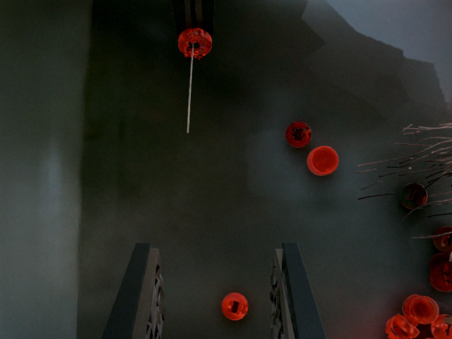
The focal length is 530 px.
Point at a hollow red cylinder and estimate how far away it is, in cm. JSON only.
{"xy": [323, 160], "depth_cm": 27.0}
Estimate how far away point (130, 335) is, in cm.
11.3
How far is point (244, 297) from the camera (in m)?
0.269
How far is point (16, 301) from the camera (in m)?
0.272
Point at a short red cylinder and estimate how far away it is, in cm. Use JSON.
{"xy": [306, 132], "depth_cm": 26.7}
